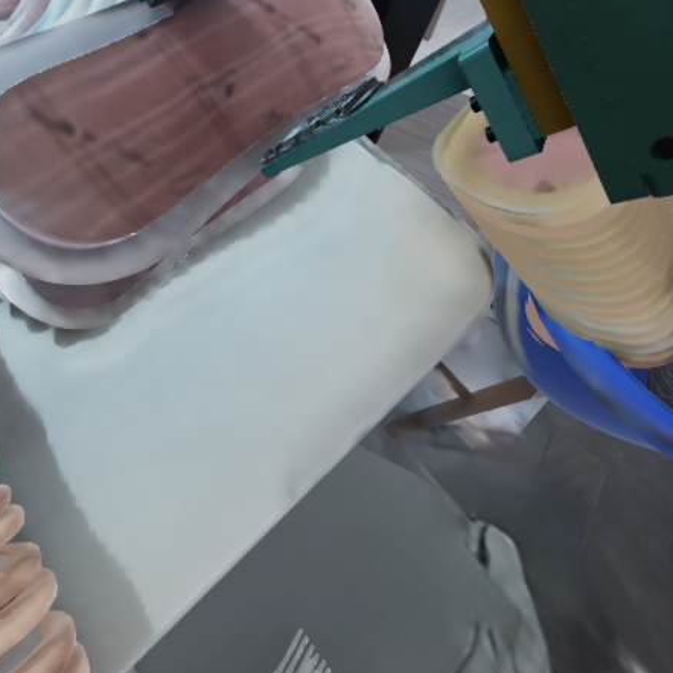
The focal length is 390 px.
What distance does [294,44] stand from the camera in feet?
0.421

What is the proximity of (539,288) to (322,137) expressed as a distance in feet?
0.602

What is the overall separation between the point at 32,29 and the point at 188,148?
168 mm

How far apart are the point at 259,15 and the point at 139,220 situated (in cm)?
8.8

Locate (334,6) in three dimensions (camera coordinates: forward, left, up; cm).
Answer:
(14.0, 0.2, 13.9)

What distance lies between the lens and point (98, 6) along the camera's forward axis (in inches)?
6.28

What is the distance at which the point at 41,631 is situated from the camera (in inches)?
4.89

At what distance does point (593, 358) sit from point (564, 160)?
0.373 feet

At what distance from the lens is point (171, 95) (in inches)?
4.19

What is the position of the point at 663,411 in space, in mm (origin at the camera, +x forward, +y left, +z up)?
(262, -162, -28)

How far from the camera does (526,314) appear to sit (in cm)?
33.3

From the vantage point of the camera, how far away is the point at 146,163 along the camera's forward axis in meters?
0.106

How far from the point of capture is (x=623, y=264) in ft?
0.759

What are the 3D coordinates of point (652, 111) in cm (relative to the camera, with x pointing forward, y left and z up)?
(7.4, -5.2, 4.1)

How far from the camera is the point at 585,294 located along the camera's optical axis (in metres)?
0.243

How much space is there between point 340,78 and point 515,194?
11.0 centimetres

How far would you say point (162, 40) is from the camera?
102 millimetres
